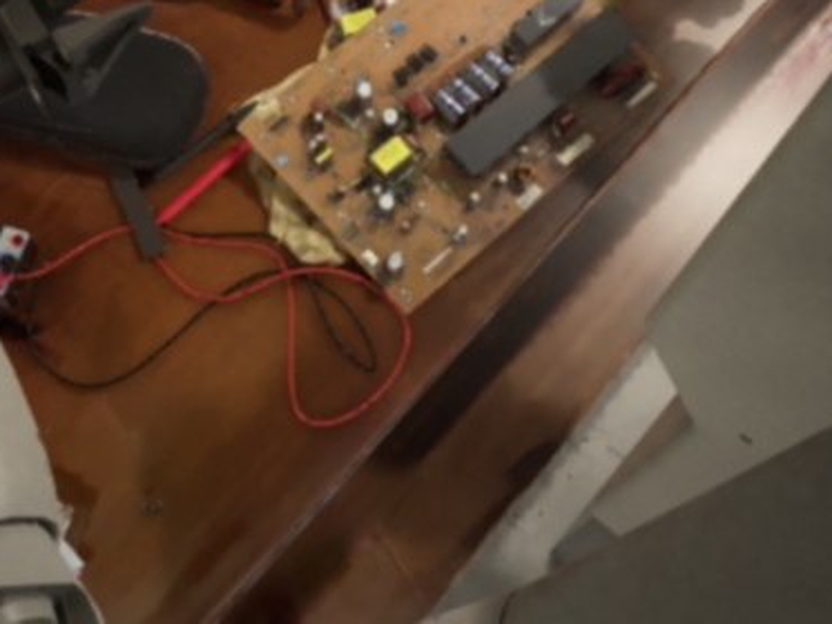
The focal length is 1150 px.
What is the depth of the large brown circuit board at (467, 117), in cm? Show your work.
True span ≈ 22.4 cm
Edges: (377, 13), (539, 199)
Span in pixels = √((539 − 377)² + (199 − 13)²) = 247 px
Distance = focal length × true span / span in pixels = 1150 × 22.4 / 247 = 104.3 cm
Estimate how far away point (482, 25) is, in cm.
105.8
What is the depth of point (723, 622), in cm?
32.9
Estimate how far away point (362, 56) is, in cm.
104.6
